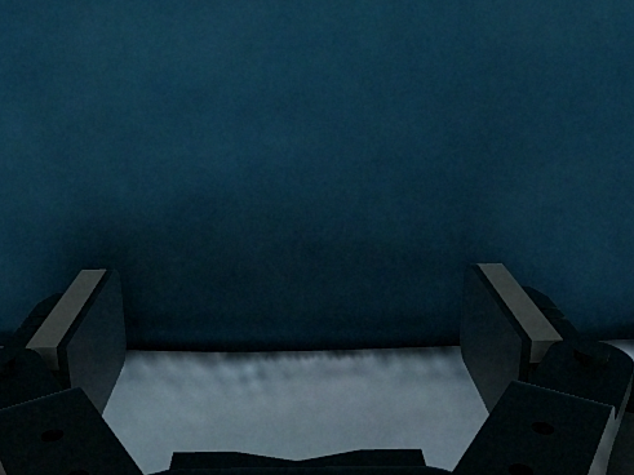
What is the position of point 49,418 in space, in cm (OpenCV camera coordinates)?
(-3.2, 2.1, 8.4)

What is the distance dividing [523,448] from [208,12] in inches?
3.99

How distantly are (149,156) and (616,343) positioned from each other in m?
0.11

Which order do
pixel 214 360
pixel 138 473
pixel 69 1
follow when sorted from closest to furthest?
pixel 138 473, pixel 69 1, pixel 214 360

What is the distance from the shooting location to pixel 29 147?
149mm

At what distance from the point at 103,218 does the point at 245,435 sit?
5.8 centimetres

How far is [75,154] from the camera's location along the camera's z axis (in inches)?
5.89

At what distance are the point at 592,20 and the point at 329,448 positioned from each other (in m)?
0.11

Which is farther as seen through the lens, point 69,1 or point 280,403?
point 280,403

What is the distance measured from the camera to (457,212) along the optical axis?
0.16 meters

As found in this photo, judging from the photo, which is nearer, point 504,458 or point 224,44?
point 504,458

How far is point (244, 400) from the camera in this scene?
16.1 centimetres

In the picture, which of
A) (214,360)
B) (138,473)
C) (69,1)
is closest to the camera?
(138,473)

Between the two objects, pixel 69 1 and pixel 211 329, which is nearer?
pixel 69 1

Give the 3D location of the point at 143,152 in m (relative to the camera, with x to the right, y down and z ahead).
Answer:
(-0.036, -0.018, 0.150)

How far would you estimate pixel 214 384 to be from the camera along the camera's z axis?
6.31 inches

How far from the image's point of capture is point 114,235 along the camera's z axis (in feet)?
0.51

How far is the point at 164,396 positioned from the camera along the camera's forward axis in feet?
0.53

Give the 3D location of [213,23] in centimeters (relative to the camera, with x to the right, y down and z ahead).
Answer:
(-2.0, -4.2, 14.2)

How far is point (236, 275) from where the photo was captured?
0.16 metres

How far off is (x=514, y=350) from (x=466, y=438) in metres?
0.05

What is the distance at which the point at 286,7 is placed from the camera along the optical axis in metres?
0.14
